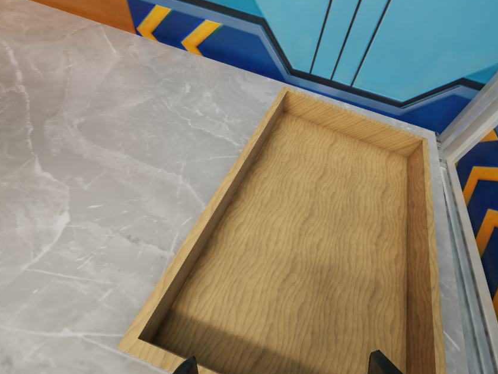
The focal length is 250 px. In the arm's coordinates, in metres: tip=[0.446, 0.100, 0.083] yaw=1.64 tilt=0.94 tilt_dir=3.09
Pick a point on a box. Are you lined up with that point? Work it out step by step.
Box: at (240, 289)
Spot straight below the gripper: (251, 368)
Offset right in the image ≈ -0.012 m
Offset up in the image ≈ 0.054 m
Image right, in the arm's axes = (cos(yaw), sin(yaw)) = (cos(1.64), sin(1.64)) = (-0.069, 0.998)
Image up, in the arm's axes = (-sin(yaw), cos(yaw)) = (-0.998, -0.069)
Move = offset right * image right + offset up * image up = -0.012 * (-0.069, 0.998) + 0.054 * (-0.998, -0.069) = (-0.053, -0.016) m
Goal = tip + move = (0.446, 0.100) + (-0.053, -0.016) = (0.393, 0.084) m
Length of the move = sqrt((-0.053)^2 + (-0.016)^2) = 0.055 m
Lined up (within 0.02 m)? 0.055 >= 0.02, so no
